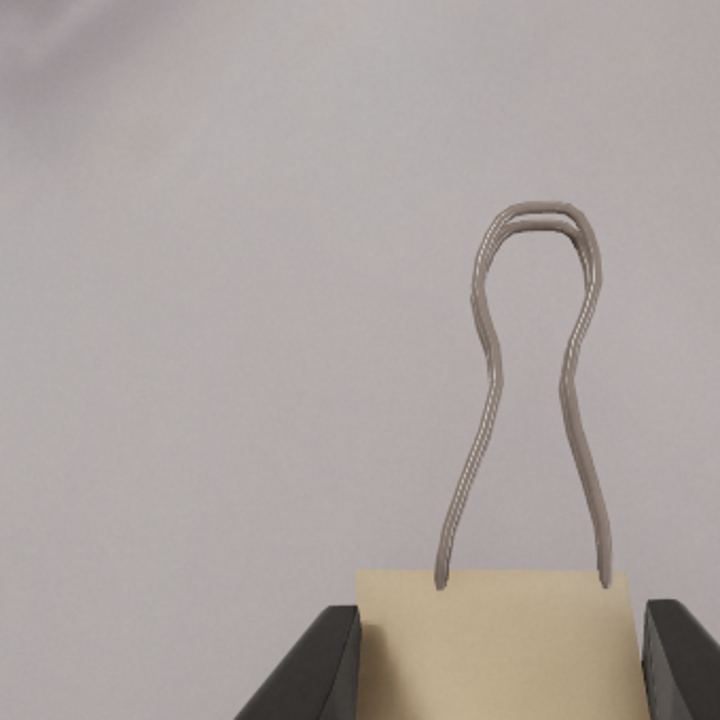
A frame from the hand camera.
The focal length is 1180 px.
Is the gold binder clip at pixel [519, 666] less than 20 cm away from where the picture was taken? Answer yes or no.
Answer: yes
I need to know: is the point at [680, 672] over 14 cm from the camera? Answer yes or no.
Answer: no
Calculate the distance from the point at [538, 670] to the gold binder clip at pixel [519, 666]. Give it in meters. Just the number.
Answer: 0.002
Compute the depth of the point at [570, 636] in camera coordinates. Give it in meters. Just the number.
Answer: 0.108
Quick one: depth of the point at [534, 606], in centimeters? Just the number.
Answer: 11.0
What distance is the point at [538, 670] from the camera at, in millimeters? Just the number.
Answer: 106
